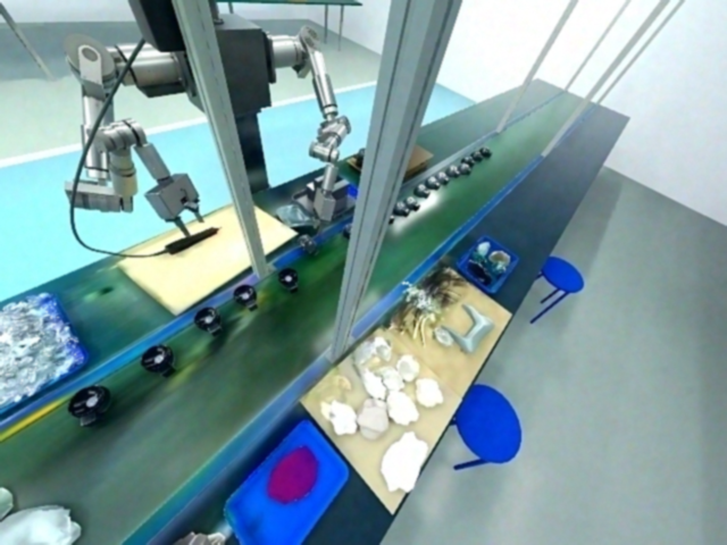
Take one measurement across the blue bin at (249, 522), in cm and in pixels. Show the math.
True span ≈ 19.5 cm
Opposite edges: (258, 466), (316, 521)
Span in the image = √((316 - 258)² + (521 - 466)²) = 80 px
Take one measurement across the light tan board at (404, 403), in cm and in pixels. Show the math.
True span ≈ 38.7 cm
Opposite edges: (346, 457), (436, 375)
Span in the image = √((436 - 346)² + (457 - 375)²) = 122 px
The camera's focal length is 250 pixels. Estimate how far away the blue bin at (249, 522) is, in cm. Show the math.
Depth = focal length × true span / span in the image = 250 × 19.5 / 80 = 60.9 cm
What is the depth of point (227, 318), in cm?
88.8
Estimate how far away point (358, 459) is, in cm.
71.2
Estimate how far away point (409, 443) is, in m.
0.727
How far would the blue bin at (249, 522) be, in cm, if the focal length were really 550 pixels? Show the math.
Depth = focal length × true span / span in the image = 550 × 19.5 / 80 = 134.1 cm
